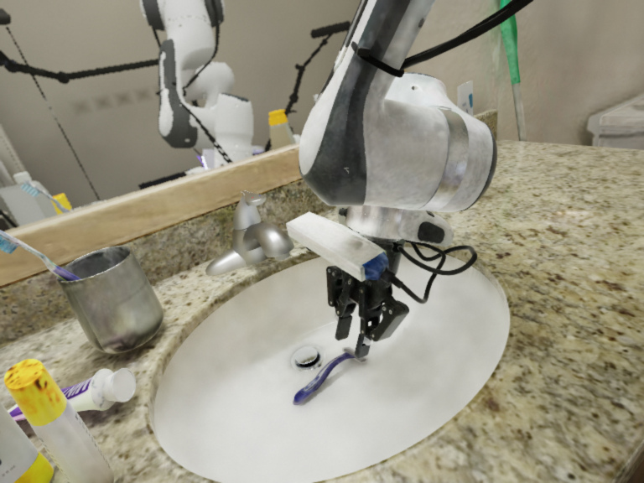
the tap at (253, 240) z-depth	0.531 m
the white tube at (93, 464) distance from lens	0.271 m
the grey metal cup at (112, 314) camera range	0.401 m
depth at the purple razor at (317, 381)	0.527 m
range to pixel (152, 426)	0.340 m
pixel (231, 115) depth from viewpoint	0.586 m
